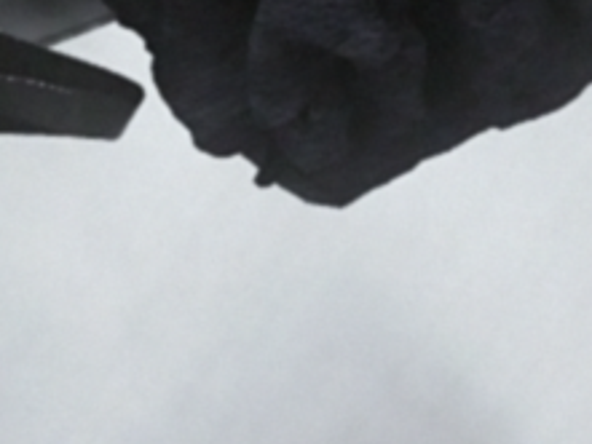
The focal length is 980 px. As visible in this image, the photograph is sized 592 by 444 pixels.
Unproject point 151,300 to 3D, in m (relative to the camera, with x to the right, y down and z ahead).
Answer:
(-0.074, 0.040, 0.546)

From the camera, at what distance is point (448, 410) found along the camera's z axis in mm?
497

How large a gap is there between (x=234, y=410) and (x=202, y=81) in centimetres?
28.7

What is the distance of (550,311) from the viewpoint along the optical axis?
51.5 centimetres

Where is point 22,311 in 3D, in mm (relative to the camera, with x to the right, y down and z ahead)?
(-139, 45, 552)

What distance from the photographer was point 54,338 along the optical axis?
1.778 ft

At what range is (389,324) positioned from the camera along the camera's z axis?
0.52 m

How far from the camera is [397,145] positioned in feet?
0.88

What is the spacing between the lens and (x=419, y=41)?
237 millimetres

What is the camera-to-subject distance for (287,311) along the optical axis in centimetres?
53.4

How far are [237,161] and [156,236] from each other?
62 millimetres

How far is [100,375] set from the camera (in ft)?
1.73

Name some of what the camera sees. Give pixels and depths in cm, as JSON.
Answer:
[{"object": "dark gray towel", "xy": [317, 1], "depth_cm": 22.4}]
